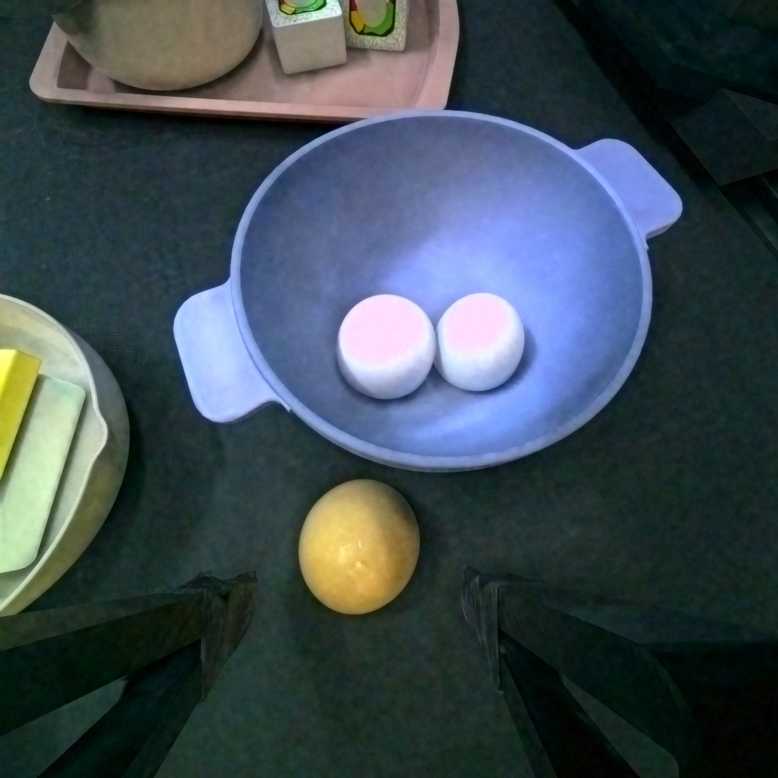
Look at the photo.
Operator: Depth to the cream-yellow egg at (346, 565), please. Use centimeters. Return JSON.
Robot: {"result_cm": 9.4}
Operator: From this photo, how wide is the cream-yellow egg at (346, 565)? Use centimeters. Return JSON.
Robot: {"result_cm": 4.0}
